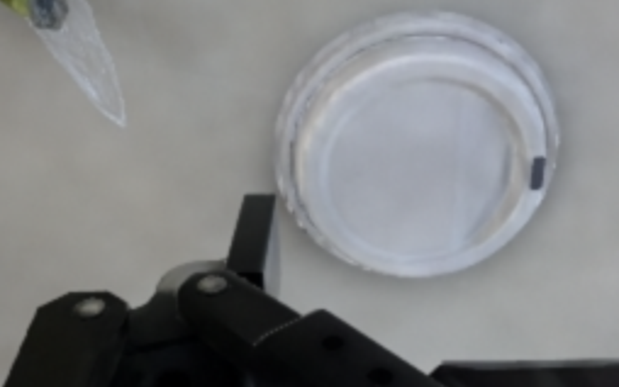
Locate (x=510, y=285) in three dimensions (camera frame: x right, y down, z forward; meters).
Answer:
(0.073, 0.033, 0.256)

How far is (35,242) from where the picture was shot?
247 mm

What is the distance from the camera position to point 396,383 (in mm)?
85

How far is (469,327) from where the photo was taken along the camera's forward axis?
0.864 feet

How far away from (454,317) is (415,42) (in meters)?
0.106

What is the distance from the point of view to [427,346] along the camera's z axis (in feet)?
0.877

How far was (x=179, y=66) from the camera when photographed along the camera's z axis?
221 millimetres

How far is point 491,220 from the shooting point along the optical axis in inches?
9.01

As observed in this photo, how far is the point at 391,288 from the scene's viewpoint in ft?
0.839

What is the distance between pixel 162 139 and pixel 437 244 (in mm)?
94

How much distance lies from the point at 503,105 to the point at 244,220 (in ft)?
0.326

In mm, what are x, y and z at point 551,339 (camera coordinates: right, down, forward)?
(91, 55, 266)

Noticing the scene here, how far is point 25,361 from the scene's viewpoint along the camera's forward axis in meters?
0.099

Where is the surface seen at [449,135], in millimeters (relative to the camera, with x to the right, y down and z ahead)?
(42, -17, 213)

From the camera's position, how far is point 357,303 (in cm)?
25.8

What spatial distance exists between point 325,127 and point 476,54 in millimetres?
49
